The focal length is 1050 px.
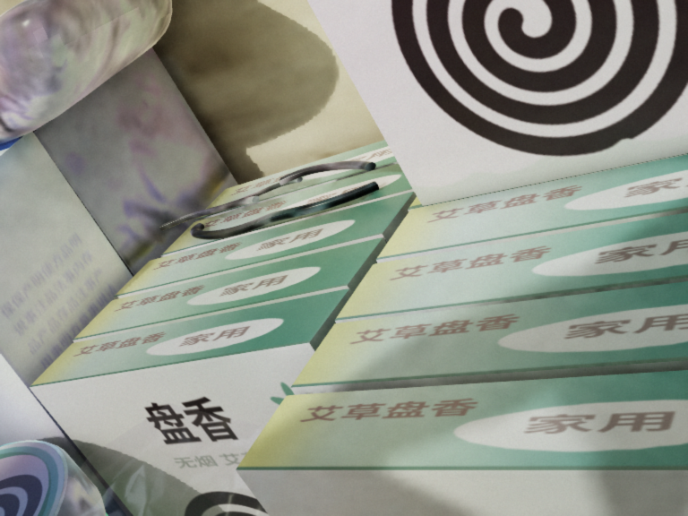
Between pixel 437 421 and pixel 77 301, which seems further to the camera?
pixel 77 301

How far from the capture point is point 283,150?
1.520 ft

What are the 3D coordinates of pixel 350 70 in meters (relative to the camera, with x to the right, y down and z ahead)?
(0.002, -0.054, 0.302)

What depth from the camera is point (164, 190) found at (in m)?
0.448

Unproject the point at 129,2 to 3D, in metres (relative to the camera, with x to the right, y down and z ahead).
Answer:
(-0.078, -0.093, 0.379)

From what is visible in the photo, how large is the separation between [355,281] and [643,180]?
0.088 metres

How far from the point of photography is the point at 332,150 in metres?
0.450

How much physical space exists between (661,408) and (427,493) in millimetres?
53

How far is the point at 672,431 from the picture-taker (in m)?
0.188

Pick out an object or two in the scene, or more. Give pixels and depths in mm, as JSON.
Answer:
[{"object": "spectacles", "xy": [207, 235], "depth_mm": 405}]

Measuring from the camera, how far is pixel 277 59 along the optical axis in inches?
17.06

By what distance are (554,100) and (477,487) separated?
0.114 m

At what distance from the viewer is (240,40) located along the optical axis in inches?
17.17

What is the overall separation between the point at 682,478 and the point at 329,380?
0.104m

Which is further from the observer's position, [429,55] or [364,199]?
[364,199]

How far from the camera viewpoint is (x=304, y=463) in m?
0.238

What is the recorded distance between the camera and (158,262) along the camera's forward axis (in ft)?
1.382

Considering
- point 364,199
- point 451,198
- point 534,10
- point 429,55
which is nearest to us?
point 534,10
